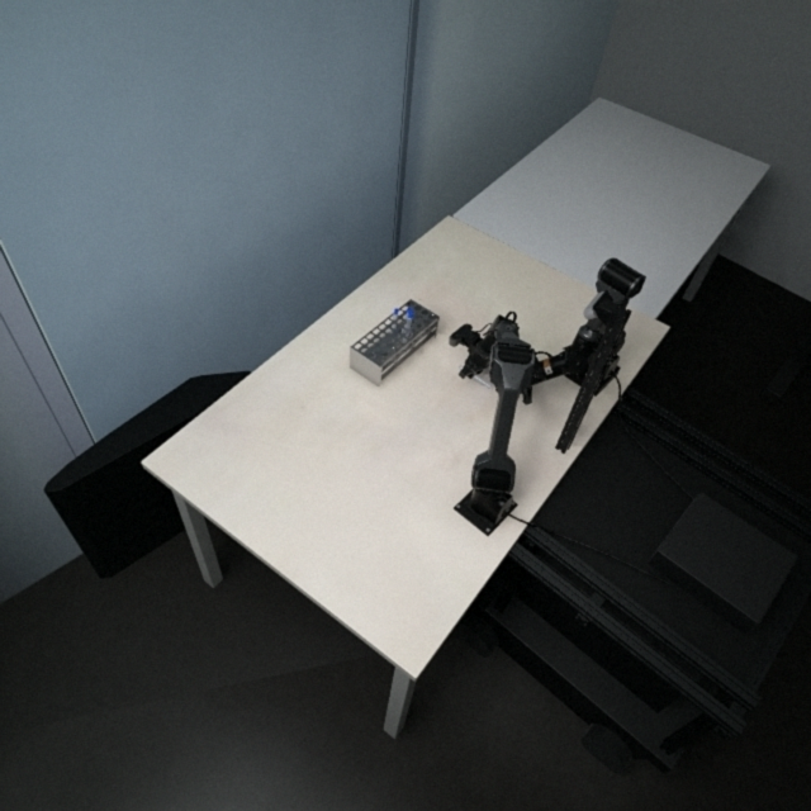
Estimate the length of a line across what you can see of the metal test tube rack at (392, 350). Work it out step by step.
Real size ≈ 29.1 cm
Opposite edges: (357, 372), (429, 310)
Size in pixels = sqrt((429 - 357)^2 + (372 - 310)^2) = 95 px
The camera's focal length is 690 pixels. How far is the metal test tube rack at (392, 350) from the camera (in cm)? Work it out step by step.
Distance = focal length * real size / size in pixels = 690 * 29.1 / 95 = 211.4 cm
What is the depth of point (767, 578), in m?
1.605
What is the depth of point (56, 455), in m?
1.965
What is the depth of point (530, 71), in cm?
294.7
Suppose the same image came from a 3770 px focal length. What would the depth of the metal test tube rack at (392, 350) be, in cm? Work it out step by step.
Distance = focal length * real size / size in pixels = 3770 * 29.1 / 95 = 1154.8 cm
